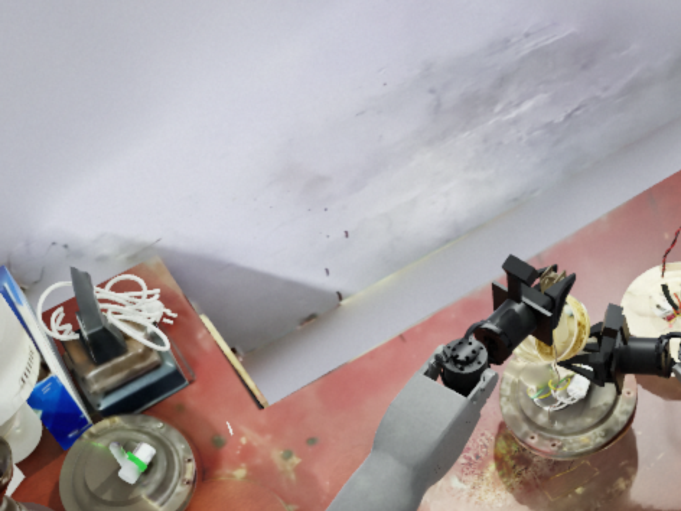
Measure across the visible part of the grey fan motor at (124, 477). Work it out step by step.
Physical size ~ 22.3 cm
Edges: (59, 477), (197, 477)
Size in pixels = 197 - 59 = 138 px
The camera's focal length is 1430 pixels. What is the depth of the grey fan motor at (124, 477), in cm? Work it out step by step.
Depth = focal length * physical size / size in pixels = 1430 * 22.3 / 138 = 231.1 cm
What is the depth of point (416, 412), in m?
1.876
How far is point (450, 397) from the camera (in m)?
1.882
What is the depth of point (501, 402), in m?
2.296
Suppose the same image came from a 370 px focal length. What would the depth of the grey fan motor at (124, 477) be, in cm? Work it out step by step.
Depth = focal length * physical size / size in pixels = 370 * 22.3 / 138 = 59.8 cm
